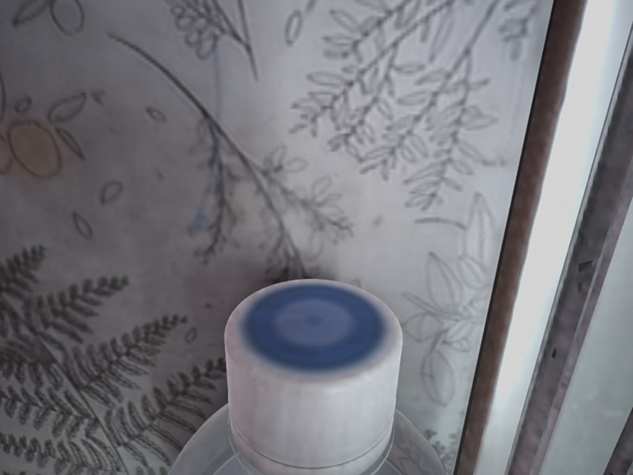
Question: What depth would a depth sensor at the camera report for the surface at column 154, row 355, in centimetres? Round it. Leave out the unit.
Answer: 11

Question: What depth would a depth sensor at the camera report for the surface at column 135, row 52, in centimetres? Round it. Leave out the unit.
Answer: 8

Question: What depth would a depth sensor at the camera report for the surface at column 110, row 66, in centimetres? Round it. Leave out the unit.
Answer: 8

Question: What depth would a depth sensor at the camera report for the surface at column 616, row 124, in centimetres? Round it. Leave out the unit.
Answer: 9

